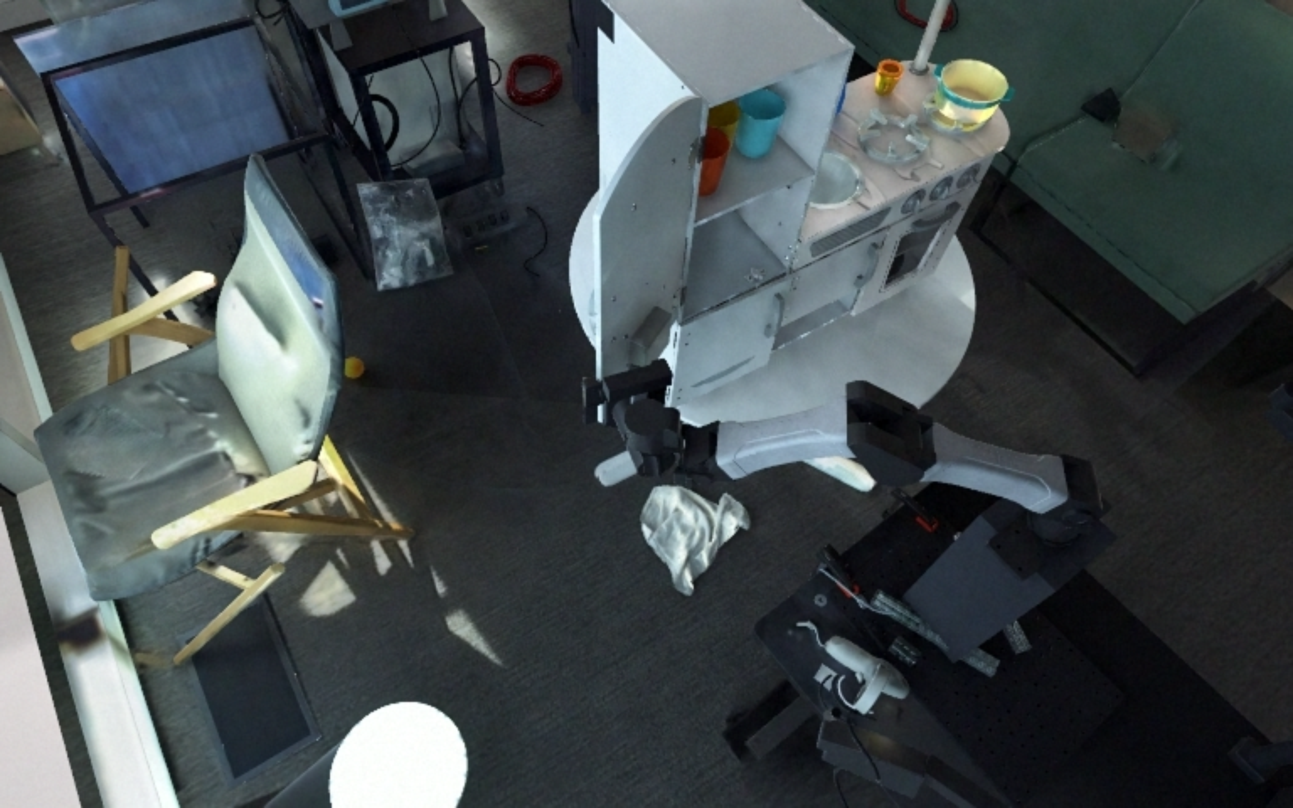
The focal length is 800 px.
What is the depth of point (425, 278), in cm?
282.2
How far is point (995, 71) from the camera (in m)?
1.577
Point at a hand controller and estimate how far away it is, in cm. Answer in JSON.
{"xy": [837, 647], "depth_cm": 142.6}
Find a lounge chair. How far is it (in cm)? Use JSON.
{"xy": [180, 480], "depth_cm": 194.2}
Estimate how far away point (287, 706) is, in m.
2.090
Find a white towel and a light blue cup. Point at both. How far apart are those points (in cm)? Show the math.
White towel: at (701, 532), depth ≈ 237.6 cm
Light blue cup: at (760, 143), depth ≈ 128.6 cm
Gap across the image ≈ 80.0 cm
Depth gap = 237.6 - 128.6 = 109.0 cm
Straight-line distance = sqrt(gap across the image^2 + depth gap^2) = sqrt(80.0^2 + 109.0^2) = 135.2 cm
